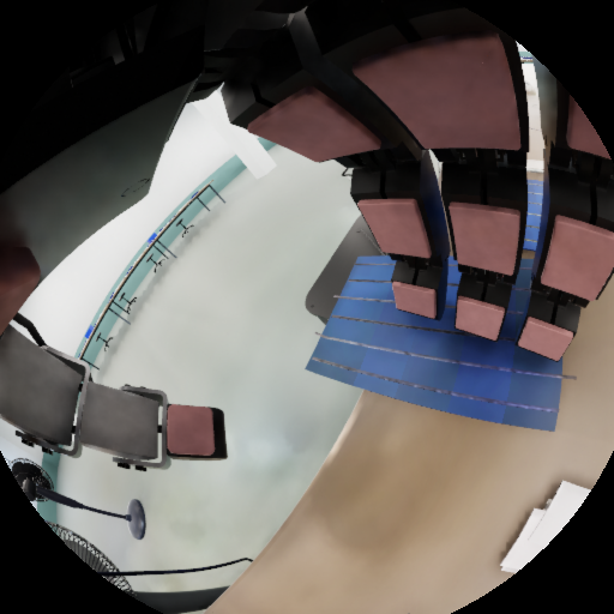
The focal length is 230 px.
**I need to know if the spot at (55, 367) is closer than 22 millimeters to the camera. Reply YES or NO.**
NO

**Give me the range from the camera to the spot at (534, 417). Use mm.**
approximately 62 millimeters

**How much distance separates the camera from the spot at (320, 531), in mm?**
approximately 84 millimeters

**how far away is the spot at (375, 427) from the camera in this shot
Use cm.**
approximately 10.9 centimeters

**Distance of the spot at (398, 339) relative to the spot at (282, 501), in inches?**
approximately 39.9 inches

